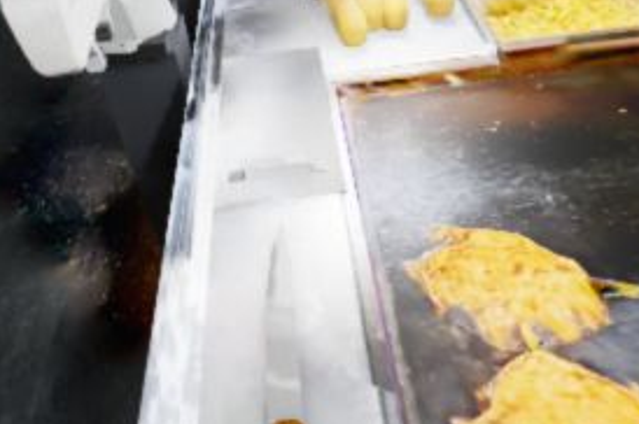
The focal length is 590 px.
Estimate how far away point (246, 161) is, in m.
0.665
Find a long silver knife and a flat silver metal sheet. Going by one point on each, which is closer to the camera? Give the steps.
Long silver knife: at (281, 352), depth ≈ 48.9 cm
Flat silver metal sheet: at (264, 145), depth ≈ 70.9 cm
Comparison: 48.9 < 70.9
Answer: long silver knife
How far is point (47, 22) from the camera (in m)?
0.433
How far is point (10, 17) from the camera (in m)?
0.432
